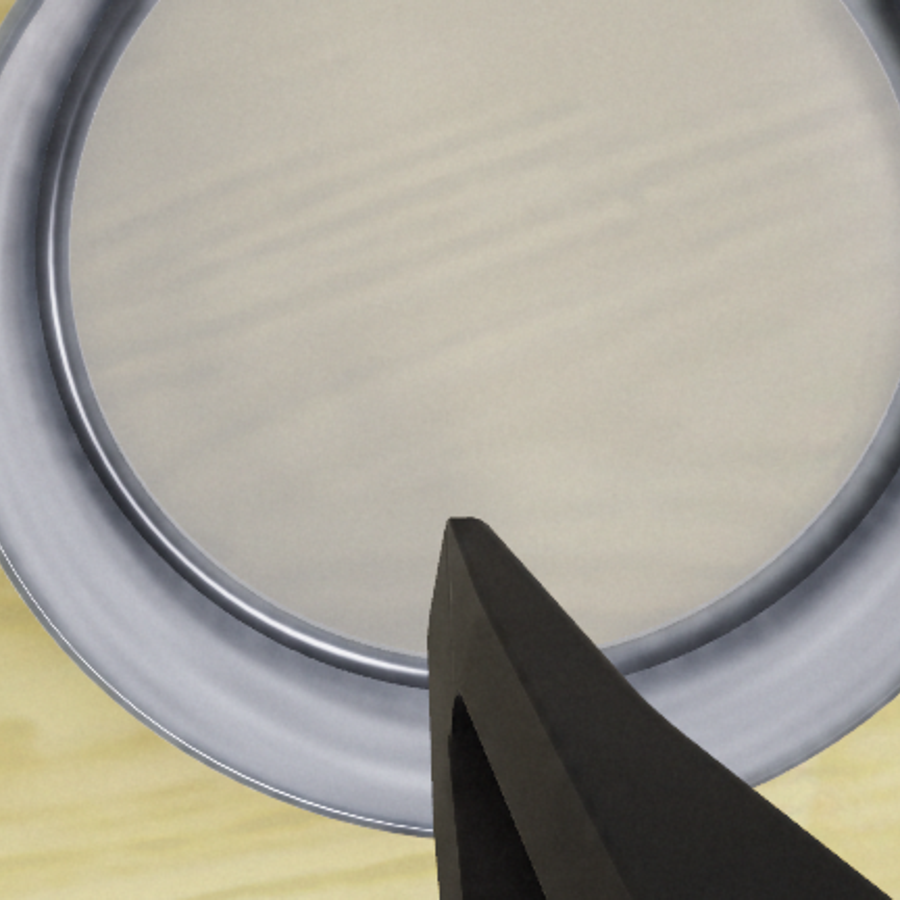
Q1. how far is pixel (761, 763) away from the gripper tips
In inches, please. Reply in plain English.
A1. 4.4 in, roughly.

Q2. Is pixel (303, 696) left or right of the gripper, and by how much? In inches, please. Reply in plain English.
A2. It comes to 0.3 in right.

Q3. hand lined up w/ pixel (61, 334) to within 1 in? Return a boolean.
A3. false

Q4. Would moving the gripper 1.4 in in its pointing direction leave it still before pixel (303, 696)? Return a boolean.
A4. true

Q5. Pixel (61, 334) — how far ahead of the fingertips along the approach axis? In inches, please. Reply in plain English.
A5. 4.0 in from the fingertips.

